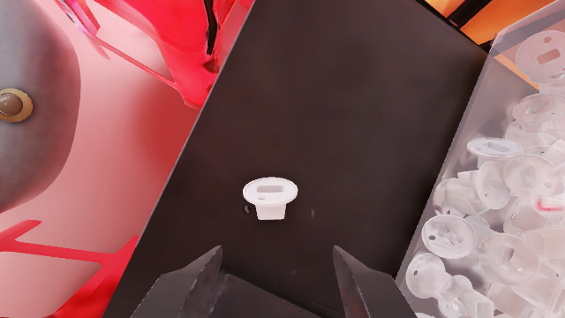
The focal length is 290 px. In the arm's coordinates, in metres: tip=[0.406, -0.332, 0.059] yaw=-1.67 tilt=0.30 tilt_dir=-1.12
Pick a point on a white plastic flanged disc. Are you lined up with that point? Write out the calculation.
White plastic flanged disc: pixel (265, 189)
Spot straight below the gripper: (253, 216)
Error right in the image ≈ 0.006 m
Error up in the image ≈ 0.019 m
Image right, in the arm's axes = (cos(yaw), sin(yaw)) = (cos(-1.67), sin(-1.67)) = (-0.099, -0.995)
Image up, in the arm's axes = (-sin(yaw), cos(yaw)) = (0.995, -0.099)
Move = error right × image right + error up × image up = 0.006 × (-0.099, -0.995) + 0.019 × (0.995, -0.099) = (0.018, -0.008) m
Goal = tip + move = (0.406, -0.332) + (0.018, -0.008) = (0.424, -0.340) m
Distance to move = √(0.018² + (-0.008)²) = 0.01970 m
Lined up (within 0.02 m)? 0.01970 < 0.02, so yes
